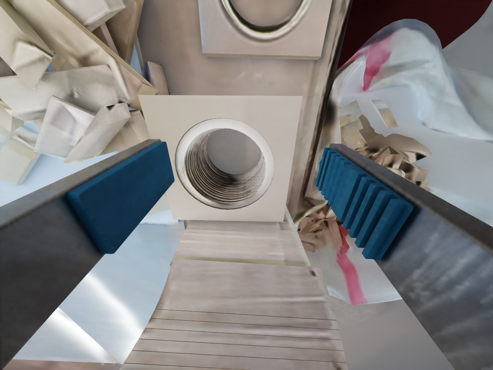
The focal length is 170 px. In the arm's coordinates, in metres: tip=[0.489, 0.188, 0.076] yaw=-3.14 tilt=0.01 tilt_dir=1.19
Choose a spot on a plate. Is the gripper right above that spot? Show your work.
Plate: pixel (225, 41)
Spot straight below the gripper: (247, 133)
Gap right in the picture ≈ -0.026 m
Gap up in the picture ≈ 0.075 m
Picture right, in the arm's axes = (cos(yaw), sin(yaw)) = (cos(-3.14), sin(-3.14)) = (-1.000, -0.002)
Picture up, in the arm's axes = (-sin(yaw), cos(yaw)) = (0.002, -1.000)
Move = gap right · picture right + gap up · picture up = -0.026 · (-1.000, -0.002) + 0.075 · (0.002, -1.000) = (0.026, -0.075) m
Goal = tip + move = (0.489, 0.188) + (0.026, -0.075) = (0.515, 0.113) m
Length of the move = √(0.026² + (-0.075)²) = 0.079 m
Lined up (within 0.02 m)? 0.079 ≥ 0.02, so no
